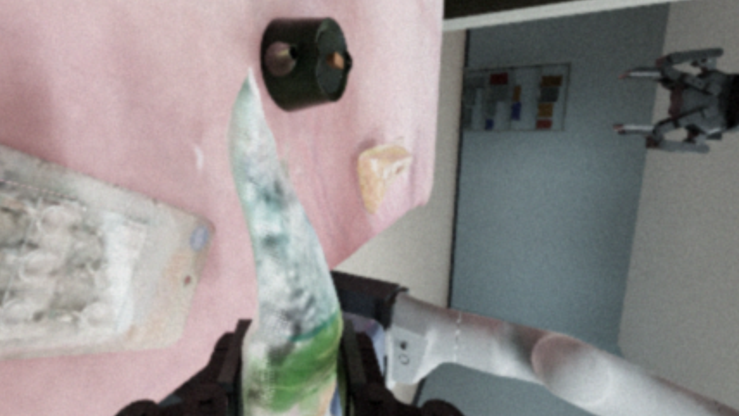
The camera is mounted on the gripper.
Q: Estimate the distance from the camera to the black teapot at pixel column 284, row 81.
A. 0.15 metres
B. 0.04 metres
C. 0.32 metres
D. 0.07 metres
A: C.
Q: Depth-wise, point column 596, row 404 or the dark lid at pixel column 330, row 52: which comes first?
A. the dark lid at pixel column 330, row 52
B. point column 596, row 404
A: A.
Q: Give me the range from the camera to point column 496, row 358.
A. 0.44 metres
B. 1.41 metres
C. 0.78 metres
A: C.
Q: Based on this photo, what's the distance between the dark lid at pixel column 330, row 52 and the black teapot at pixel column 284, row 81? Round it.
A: 0.06 metres
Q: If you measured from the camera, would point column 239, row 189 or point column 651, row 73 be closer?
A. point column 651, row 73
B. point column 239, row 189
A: B.
